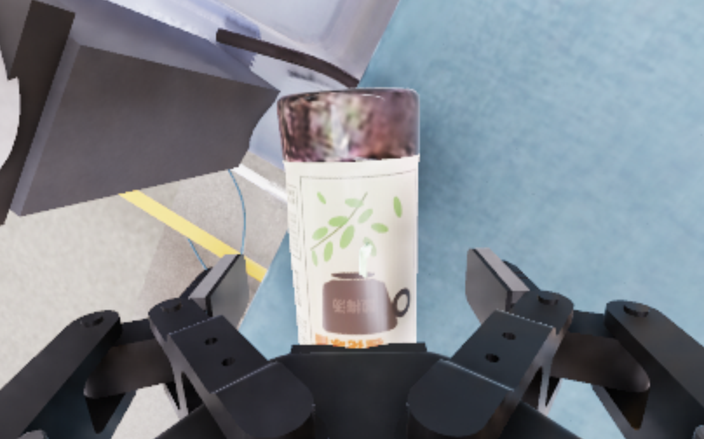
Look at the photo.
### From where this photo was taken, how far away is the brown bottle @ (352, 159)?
Its depth is about 154mm.

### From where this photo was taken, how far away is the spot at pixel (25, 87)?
Its depth is about 231mm.

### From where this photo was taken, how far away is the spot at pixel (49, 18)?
Its depth is about 218mm.

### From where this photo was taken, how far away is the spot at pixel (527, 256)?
Its depth is about 214mm.

